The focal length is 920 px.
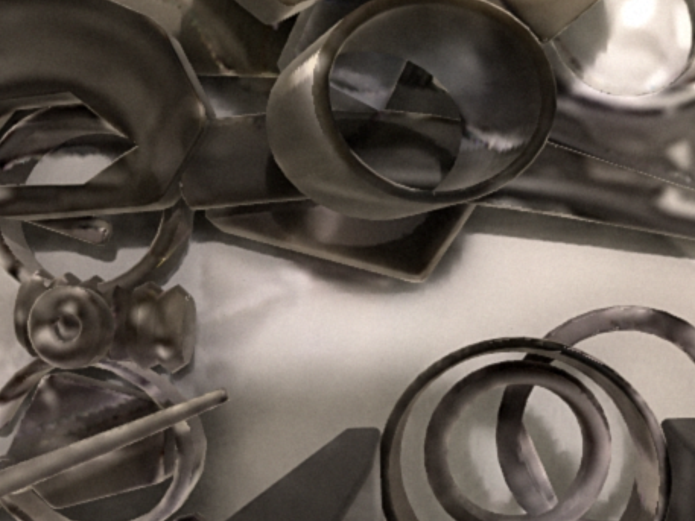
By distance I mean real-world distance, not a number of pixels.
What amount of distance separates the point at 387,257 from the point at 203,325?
3.5 centimetres

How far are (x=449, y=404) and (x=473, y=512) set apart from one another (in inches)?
0.58

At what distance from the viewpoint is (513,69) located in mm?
105

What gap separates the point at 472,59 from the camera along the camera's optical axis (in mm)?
109

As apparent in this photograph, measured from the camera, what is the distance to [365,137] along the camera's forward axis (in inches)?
5.40

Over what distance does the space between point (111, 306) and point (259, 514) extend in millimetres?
70

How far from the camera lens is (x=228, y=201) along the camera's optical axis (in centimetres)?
13.8

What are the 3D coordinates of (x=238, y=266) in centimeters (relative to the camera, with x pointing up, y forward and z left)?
(-0.1, 15.6, 1.8)

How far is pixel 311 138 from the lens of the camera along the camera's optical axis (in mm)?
107

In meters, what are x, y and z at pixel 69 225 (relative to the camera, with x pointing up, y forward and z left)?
(0.005, 0.147, 0.042)

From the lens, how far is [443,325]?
15.2 centimetres

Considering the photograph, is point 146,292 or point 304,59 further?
point 146,292

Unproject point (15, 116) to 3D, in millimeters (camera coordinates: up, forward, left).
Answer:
(24, 160, 54)

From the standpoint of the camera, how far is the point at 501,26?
0.326ft

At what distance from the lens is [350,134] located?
137 millimetres

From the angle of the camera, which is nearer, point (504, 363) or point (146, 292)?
point (504, 363)

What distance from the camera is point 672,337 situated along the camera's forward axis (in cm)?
11.6

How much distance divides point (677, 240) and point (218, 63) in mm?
80

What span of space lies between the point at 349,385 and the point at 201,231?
0.035 metres

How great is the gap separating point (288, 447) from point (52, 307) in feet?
0.142
